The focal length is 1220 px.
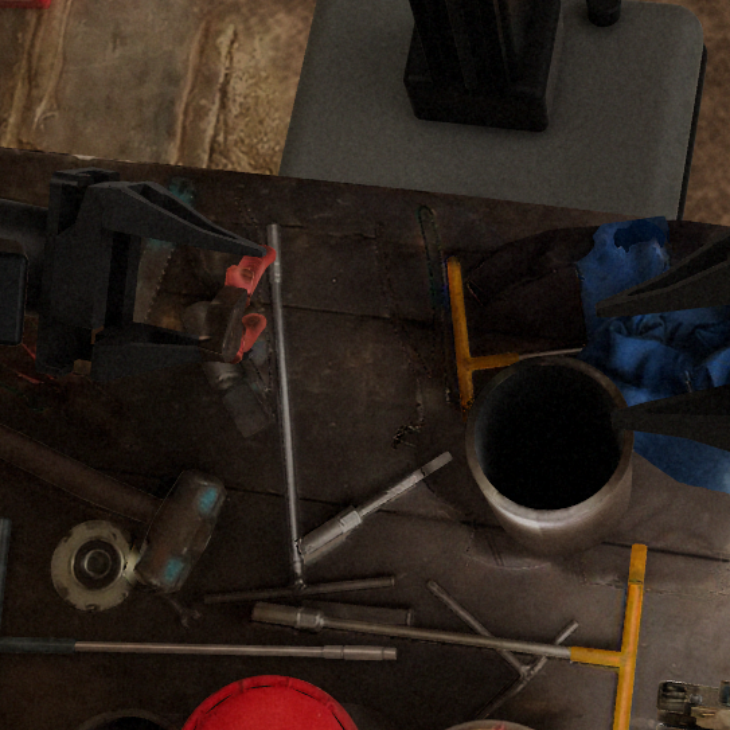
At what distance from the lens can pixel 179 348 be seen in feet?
2.090

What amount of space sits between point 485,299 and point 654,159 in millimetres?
607

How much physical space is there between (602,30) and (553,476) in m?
0.796

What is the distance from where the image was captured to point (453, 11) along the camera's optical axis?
1.206 metres

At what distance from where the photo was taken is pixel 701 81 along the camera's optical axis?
1.492 meters

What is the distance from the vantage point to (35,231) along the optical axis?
63.3 centimetres

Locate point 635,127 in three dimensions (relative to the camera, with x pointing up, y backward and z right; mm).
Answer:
(270, -1388, 307)

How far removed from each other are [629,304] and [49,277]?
29.3 cm

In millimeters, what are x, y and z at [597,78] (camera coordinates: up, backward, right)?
(328, -1414, 268)

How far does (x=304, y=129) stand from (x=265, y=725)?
961 mm

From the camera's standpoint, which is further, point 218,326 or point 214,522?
point 214,522

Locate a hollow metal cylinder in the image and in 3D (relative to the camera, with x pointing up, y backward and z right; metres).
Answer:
(553, 473), at (-0.072, -0.799, 0.125)

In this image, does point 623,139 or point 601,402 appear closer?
point 601,402

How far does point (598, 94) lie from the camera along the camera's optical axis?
1408 mm

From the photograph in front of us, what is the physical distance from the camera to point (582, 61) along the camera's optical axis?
1424 mm

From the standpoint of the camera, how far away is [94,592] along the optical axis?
2.761 feet

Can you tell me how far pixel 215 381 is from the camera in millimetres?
853

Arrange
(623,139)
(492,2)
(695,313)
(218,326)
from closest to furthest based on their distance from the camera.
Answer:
(218,326)
(695,313)
(492,2)
(623,139)
